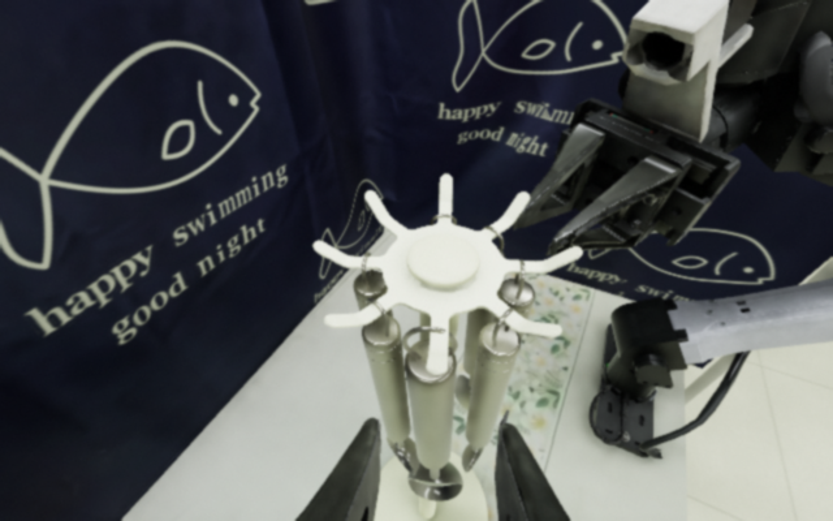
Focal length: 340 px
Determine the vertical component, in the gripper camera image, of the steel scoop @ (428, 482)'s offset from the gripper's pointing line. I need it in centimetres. 14.5 centimeters down
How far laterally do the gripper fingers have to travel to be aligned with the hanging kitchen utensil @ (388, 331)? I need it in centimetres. 2.0 centimeters to the left
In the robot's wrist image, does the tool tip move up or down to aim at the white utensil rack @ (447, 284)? up
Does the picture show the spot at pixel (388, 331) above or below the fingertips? above
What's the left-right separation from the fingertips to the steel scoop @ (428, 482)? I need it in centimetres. 0.5 centimeters to the left
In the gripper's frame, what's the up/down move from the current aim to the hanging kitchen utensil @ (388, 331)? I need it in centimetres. 0.6 centimeters up
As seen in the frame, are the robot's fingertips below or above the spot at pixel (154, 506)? above
